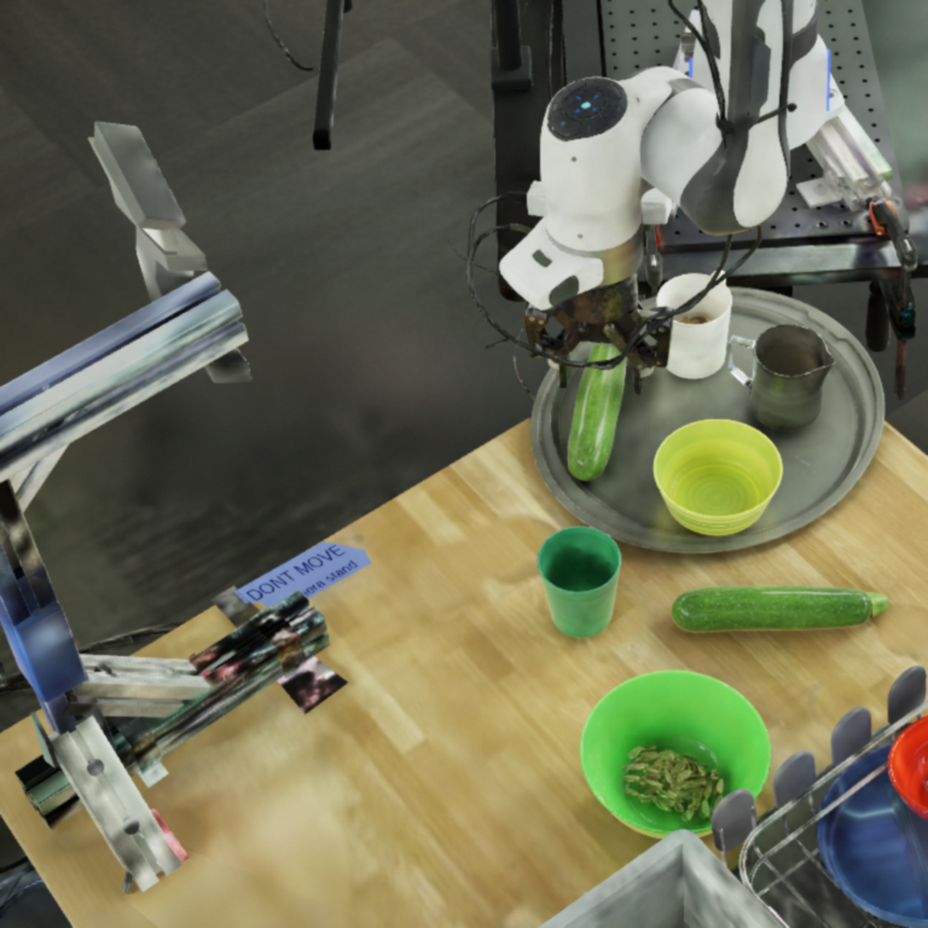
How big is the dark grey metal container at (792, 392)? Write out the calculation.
Physical span: about 10.2 cm
Edge pixels: (772, 327), (795, 429)
Apparent span = sqrt((795 - 772)^2 + (429 - 327)^2) = 105 px
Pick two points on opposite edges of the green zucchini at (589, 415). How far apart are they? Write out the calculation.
Physical span: about 4.2 cm
Edge pixels: (573, 412), (616, 421)
Apparent span = sqrt((616 - 573)^2 + (421 - 412)^2) = 44 px
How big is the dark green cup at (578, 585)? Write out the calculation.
Physical span: about 10.2 cm
Edge pixels: (578, 526), (578, 637)
Apparent span = 637 - 526 = 111 px
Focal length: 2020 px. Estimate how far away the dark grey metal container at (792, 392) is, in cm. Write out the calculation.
Depth = focal length * physical span / apparent span = 2020 * 10.2 / 105 = 196.2 cm
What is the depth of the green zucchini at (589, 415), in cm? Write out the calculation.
Depth = focal length * physical span / apparent span = 2020 * 4.2 / 44 = 192.8 cm
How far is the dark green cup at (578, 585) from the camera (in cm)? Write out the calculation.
Depth = focal length * physical span / apparent span = 2020 * 10.2 / 111 = 185.6 cm
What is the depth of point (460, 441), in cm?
300.3
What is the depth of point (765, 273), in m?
2.116
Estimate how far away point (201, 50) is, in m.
3.648
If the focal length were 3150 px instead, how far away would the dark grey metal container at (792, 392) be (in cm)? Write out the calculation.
Depth = focal length * physical span / apparent span = 3150 * 10.2 / 105 = 306.0 cm
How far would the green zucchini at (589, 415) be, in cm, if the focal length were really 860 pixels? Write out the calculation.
Depth = focal length * physical span / apparent span = 860 * 4.2 / 44 = 82.1 cm
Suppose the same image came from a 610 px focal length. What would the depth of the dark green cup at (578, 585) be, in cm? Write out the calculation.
Depth = focal length * physical span / apparent span = 610 * 10.2 / 111 = 56.1 cm
